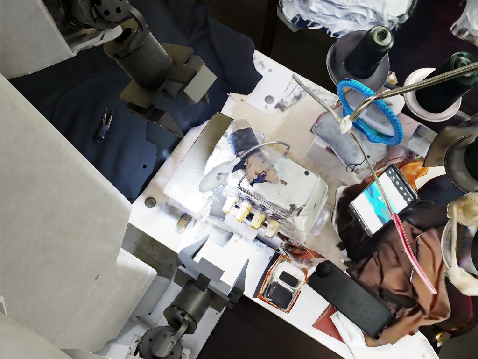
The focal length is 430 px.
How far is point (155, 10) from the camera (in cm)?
99.4
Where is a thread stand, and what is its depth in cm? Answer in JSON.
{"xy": [463, 231], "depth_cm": 63.1}
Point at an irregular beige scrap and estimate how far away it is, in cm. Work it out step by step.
Location: (267, 167)
Edges: (243, 174), (273, 164)
Apparent span = √((273 − 243)² + (174 − 164)²) = 32 px
Physical span ≈ 5.3 cm
Distance = focal length × physical span ÷ apparent span = 430 × 5.3 ÷ 32 = 71.2 cm
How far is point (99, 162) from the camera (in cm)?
89.2
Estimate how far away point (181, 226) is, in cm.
89.5
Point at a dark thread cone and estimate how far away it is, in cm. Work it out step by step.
Location: (364, 62)
Edges: (358, 43), (381, 60)
Apparent span = √((381 − 358)² + (60 − 43)²) = 29 px
Physical span ≈ 4.5 cm
Distance = focal length × physical span ÷ apparent span = 430 × 4.5 ÷ 29 = 66.7 cm
